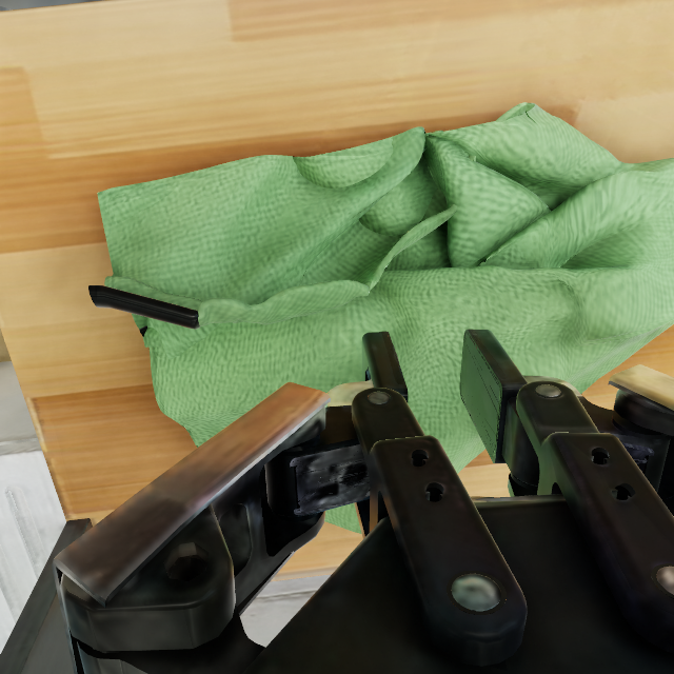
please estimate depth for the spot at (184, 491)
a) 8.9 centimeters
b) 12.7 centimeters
a
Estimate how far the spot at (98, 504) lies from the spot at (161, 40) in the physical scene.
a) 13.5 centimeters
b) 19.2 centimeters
b
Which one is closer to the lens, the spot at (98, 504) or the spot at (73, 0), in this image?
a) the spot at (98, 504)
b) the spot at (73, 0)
b
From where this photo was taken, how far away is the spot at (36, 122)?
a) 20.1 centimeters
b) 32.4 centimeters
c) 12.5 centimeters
a
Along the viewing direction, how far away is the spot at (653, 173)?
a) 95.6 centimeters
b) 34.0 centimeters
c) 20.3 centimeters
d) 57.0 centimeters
c
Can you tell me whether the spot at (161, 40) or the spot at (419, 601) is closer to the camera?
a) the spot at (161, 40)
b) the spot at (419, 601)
b
